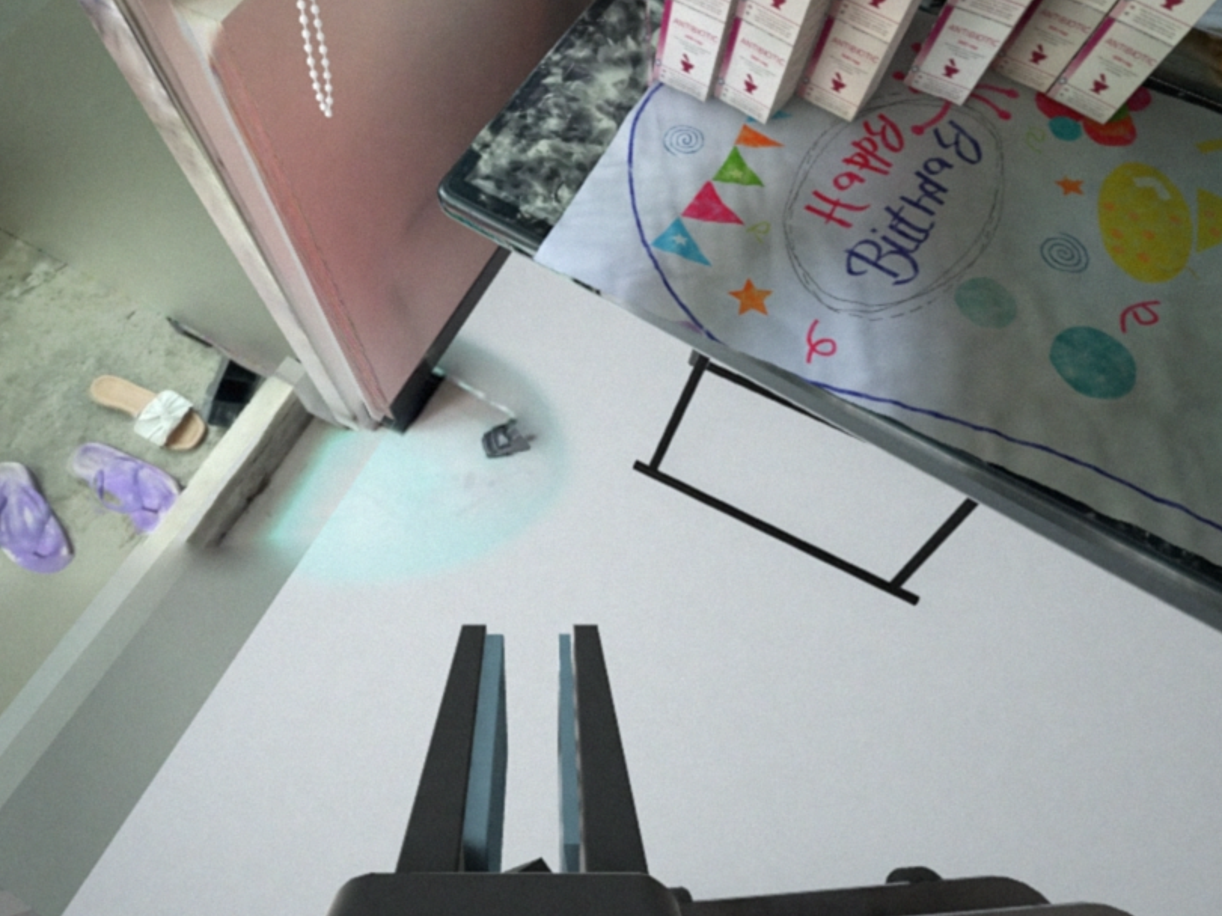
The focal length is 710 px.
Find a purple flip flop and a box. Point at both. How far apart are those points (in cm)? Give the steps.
Purple flip flop: at (115, 467), depth ≈ 123.3 cm
Box: at (746, 71), depth ≈ 74.9 cm
Difference across the image ≈ 104.7 cm
Depth difference = 123.3 − 74.9 = 48.4 cm
Distance = √(difference across the image² + depth difference²) = √(104.7² + 48.4²) = 115.3 cm
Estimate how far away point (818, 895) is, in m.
0.86
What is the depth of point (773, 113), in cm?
78.4
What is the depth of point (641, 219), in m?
0.73
